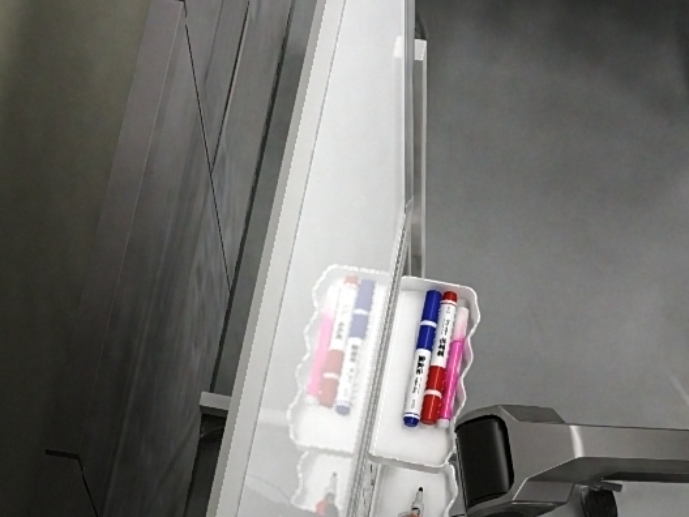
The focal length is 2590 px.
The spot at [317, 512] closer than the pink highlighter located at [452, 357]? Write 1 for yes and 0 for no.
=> 1
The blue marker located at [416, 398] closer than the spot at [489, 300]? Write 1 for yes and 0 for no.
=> 1
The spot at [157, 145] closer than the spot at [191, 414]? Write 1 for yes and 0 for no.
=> 1
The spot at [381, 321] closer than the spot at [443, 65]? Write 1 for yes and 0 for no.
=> 1
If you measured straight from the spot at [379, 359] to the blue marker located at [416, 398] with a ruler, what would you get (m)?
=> 0.14 m
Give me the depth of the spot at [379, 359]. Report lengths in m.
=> 2.48 m
